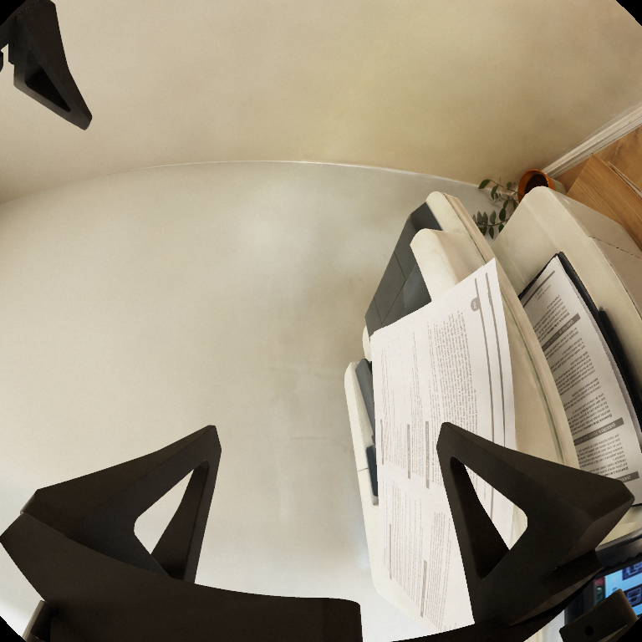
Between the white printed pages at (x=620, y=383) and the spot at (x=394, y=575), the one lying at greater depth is the spot at (x=394, y=575).
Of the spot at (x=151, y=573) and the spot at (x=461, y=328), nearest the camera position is the spot at (x=151, y=573).
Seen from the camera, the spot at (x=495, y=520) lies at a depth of 123 millimetres.
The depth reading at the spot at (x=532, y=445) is 128 millimetres.
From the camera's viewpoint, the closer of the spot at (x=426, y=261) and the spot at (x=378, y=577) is the spot at (x=426, y=261).
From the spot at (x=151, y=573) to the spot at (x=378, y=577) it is 396 millimetres.
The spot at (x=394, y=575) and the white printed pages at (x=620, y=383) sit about 286 millimetres from each other.
